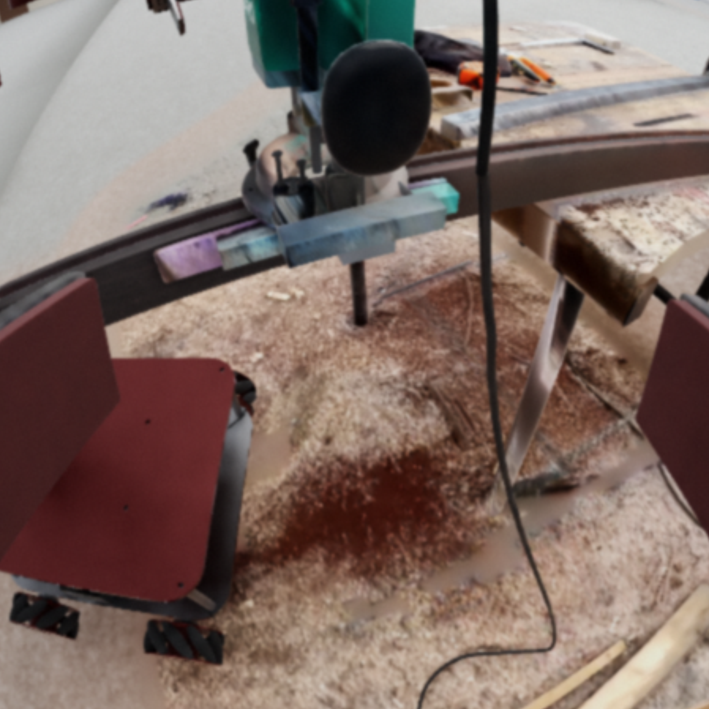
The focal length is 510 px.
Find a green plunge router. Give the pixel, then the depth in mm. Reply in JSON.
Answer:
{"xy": [367, 81], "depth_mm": 248}

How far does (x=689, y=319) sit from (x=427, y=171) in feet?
1.429

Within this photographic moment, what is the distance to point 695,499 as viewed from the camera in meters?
0.057

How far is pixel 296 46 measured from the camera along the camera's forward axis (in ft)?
1.003

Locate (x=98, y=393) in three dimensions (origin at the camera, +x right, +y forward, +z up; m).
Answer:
(-0.043, 0.077, -0.006)

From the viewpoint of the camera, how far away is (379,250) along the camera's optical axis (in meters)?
0.384

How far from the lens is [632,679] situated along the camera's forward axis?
859 mm

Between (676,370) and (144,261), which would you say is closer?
(676,370)

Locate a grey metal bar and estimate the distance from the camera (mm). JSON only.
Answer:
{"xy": [616, 93], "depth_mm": 753}

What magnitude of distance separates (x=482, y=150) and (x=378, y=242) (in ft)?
0.361

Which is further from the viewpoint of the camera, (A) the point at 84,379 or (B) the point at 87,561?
(B) the point at 87,561

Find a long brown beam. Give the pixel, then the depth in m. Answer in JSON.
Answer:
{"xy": [621, 166], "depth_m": 0.544}

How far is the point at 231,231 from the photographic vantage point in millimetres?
412

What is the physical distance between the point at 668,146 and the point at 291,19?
20.71 inches

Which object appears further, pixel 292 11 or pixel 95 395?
pixel 292 11

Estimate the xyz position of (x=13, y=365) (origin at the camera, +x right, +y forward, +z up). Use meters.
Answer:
(-0.044, 0.055, -0.001)

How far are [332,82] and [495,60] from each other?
9.3cm

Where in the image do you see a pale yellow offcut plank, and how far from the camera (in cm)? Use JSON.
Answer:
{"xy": [659, 648], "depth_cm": 89.4}

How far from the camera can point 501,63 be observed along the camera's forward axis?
2.728 feet

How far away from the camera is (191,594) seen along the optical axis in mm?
813

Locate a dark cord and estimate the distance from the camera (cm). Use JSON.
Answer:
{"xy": [485, 187], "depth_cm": 32.0}

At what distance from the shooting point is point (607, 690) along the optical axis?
854 mm
